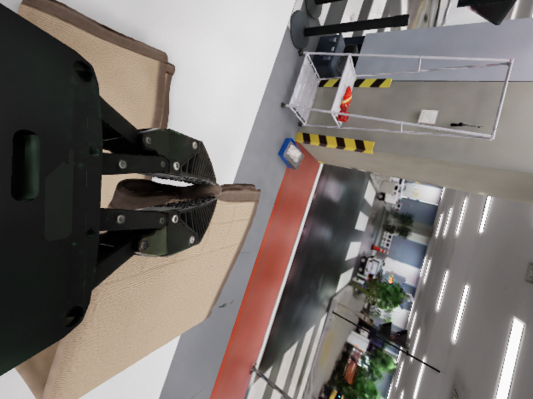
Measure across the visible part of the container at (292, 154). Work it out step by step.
Physical size ≈ 28.7 cm
Edge pixels: (283, 143), (298, 166)
Size in pixels = √((298 − 283)² + (166 − 143)²) = 27 px
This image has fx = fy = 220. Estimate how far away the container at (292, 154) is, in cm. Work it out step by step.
Distance = focal length × physical size ÷ size in pixels = 220 × 28.7 ÷ 27 = 233.9 cm
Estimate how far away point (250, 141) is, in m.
1.76
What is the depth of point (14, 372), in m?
0.31
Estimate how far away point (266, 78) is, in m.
0.59
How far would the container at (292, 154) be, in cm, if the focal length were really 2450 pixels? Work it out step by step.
Distance = focal length × physical size ÷ size in pixels = 2450 × 28.7 ÷ 27 = 2604.3 cm
